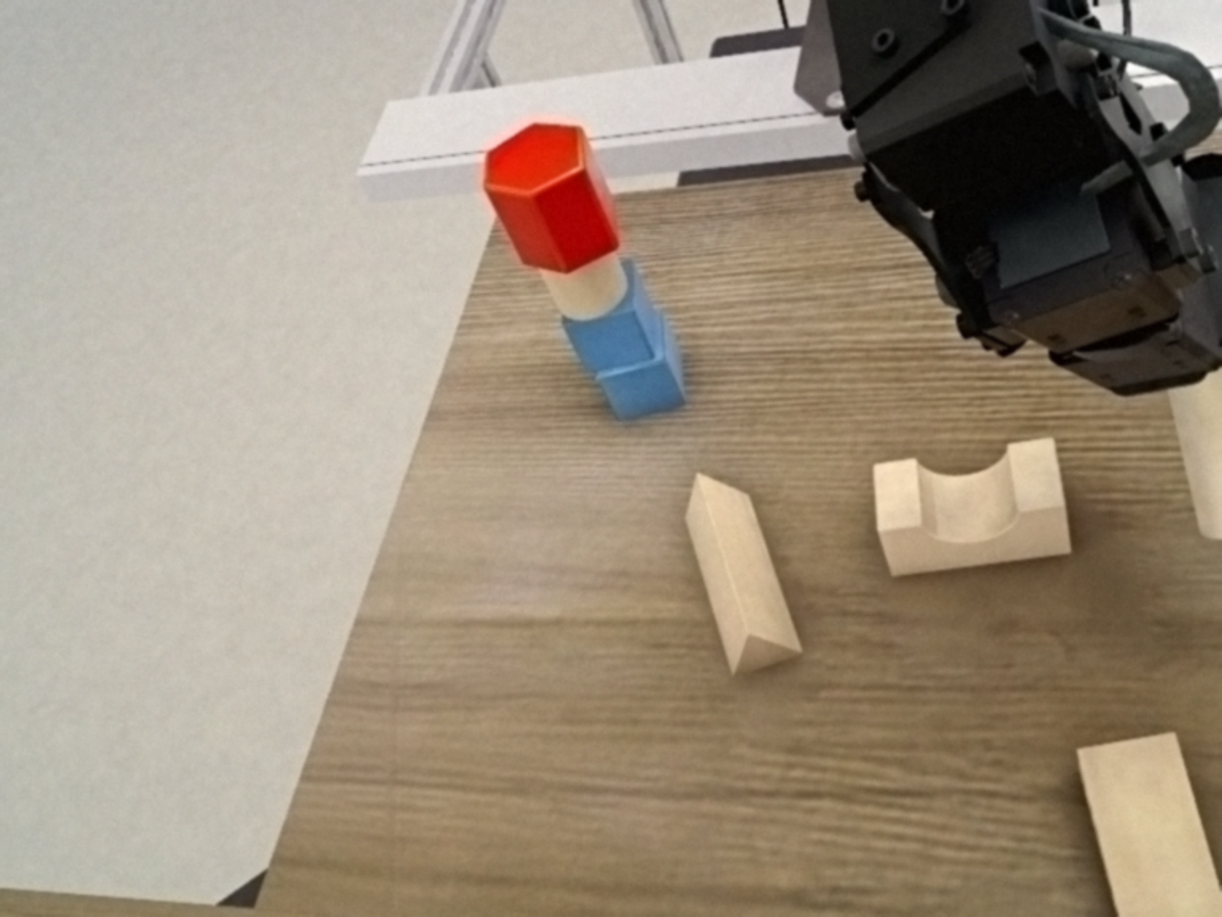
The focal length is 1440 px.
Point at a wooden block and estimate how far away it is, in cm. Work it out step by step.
Position in the image: (933, 503)
Edge pixels: (876, 521), (1064, 494)
Size in the image = √((1064 - 876)² + (521 - 494)²) = 190 px
Real size ≈ 6.1 cm
Distance from the camera = focal length · real size / size in the image = 1440 · 6.1 / 190 = 46.2 cm
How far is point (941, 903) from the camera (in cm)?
43.4
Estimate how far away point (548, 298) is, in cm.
65.7
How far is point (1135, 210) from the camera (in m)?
0.279
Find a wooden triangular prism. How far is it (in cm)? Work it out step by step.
Position in the image: (754, 604)
Edge pixels: (703, 579), (770, 557)
Size in the image = √((770 - 703)² + (579 - 557)²) = 71 px
Real size ≈ 2.6 cm
Distance from the camera = focal length · real size / size in the image = 1440 · 2.6 / 71 = 52.7 cm
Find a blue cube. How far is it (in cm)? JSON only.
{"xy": [626, 325], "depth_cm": 55.5}
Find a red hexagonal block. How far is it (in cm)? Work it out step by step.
Position in the image: (551, 177)
Edge pixels: (520, 132), (585, 264)
Size in the image = √((585 - 520)² + (264 - 132)²) = 147 px
Real size ≈ 5.2 cm
Distance from the camera = focal length · real size / size in the image = 1440 · 5.2 / 147 = 50.9 cm
